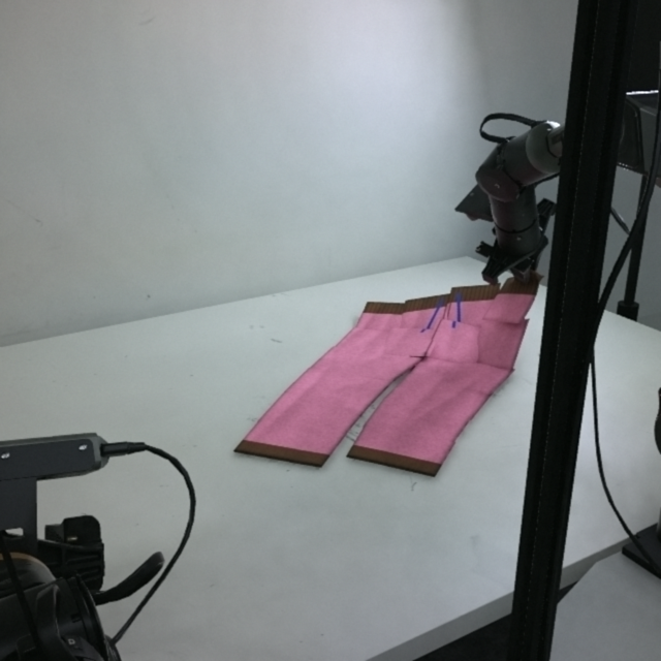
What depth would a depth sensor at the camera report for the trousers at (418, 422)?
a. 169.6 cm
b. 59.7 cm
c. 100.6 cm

c

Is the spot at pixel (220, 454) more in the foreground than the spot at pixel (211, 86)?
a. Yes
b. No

a

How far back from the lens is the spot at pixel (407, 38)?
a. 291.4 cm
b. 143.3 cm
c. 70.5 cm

b

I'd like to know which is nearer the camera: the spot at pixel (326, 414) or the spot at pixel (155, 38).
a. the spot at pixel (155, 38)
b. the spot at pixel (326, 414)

b

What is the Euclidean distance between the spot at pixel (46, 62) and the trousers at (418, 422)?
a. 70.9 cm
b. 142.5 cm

a

